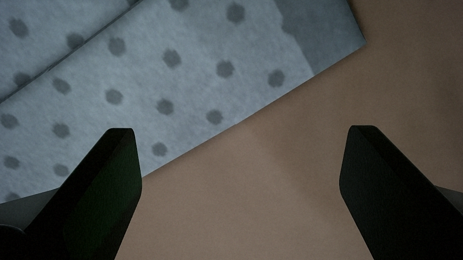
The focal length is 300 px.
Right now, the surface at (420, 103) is 13 centimeters from the gripper tips.
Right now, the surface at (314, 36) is 8 centimeters from the gripper tips.
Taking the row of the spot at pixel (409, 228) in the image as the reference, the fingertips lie above it.
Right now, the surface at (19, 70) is 13 centimeters from the gripper tips.
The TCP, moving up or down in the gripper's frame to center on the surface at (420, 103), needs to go 2 centimeters down.
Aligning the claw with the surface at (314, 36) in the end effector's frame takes 4 centimeters right and 2 centimeters up.
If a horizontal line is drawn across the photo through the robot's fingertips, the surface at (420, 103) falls above it.
